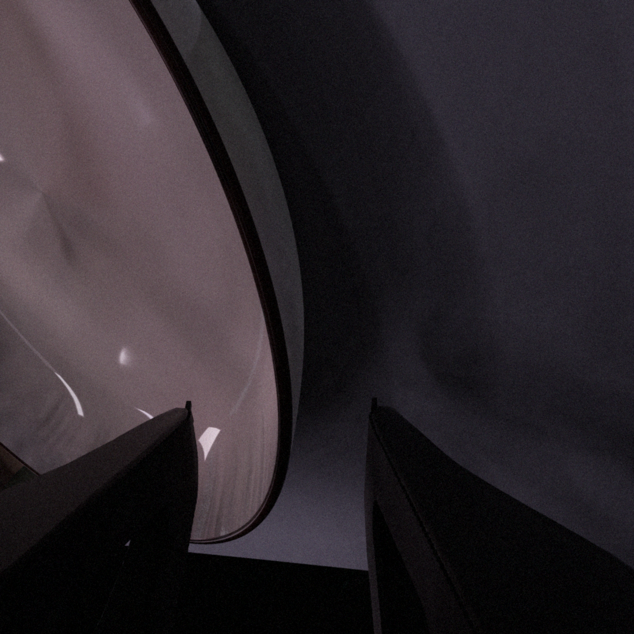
- Estimate depth: the spot at (365, 200). I need it in cm. Write numbers in words.
- Eleven centimetres.
- So how far away from us is the spot at (279, 454) in this picture, in cm? Write numbers in words.
- Eleven centimetres.
- how far is it the spot at (365, 200) to the spot at (359, 384)
I need it in cm. Write numbers in words.
- Four centimetres.
- In this picture, how far from the camera is the spot at (623, 374), in cm? Write numbers in words.
- Ten centimetres.
- Distance of the spot at (279, 454) relative to the spot at (166, 432), in cm? Write numbers in words.
- Two centimetres.
- Between the spot at (359, 384) and the spot at (166, 432), which is further from where the shot was taken?
- The spot at (359, 384).
- Estimate how far from the lens the spot at (611, 490) is. I need it in cm. Write numbers in words.
- Twelve centimetres.
